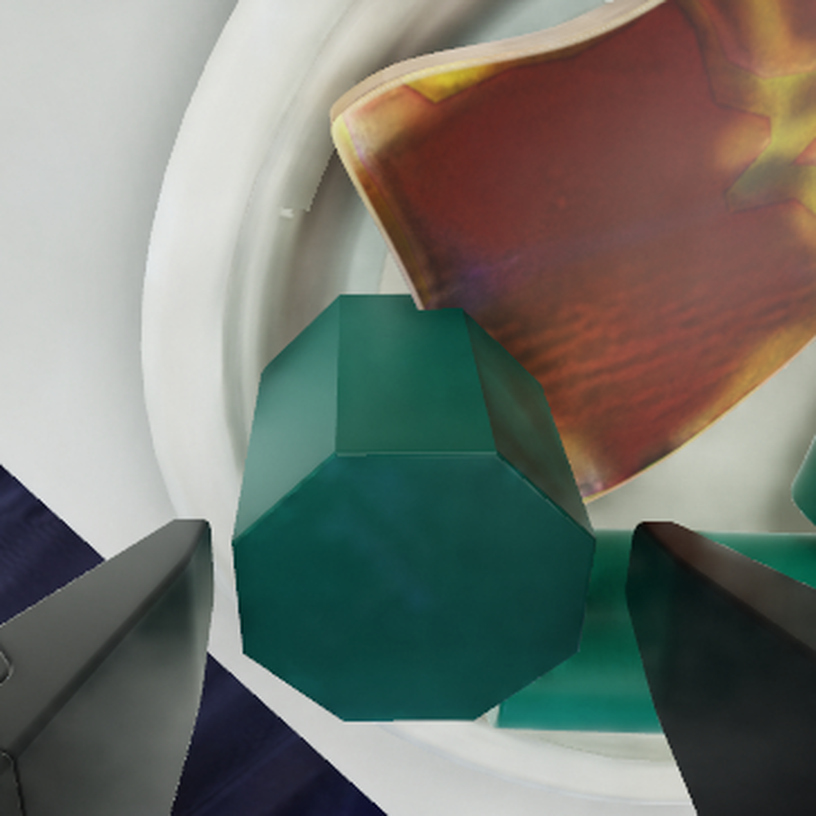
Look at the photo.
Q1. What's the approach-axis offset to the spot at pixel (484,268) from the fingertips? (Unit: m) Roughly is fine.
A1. 0.02 m

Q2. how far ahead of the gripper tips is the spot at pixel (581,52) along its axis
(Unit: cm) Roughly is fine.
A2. 2 cm

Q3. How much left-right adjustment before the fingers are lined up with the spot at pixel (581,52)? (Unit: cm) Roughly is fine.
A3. right 2 cm

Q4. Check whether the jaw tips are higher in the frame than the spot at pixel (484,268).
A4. no

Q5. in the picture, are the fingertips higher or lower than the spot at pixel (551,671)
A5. higher

